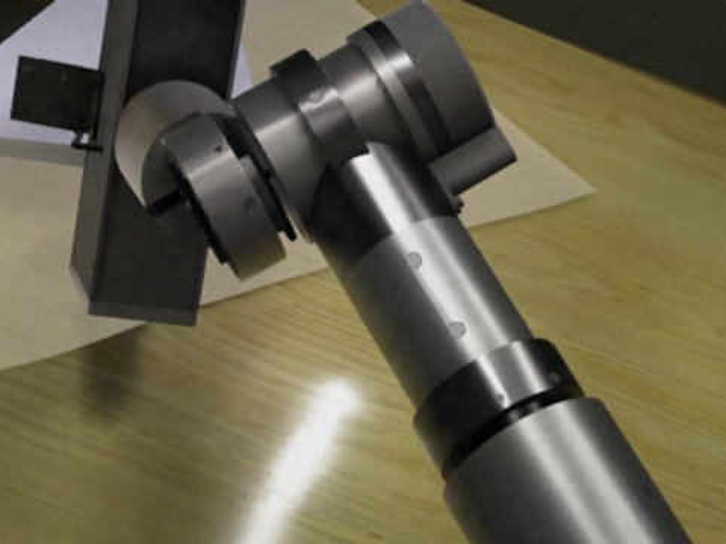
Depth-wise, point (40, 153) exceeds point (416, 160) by 29.0 cm.
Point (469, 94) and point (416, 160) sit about 2.8 cm from each other.
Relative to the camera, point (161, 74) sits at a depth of 99.8 cm.
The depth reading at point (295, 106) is 84.4 cm.
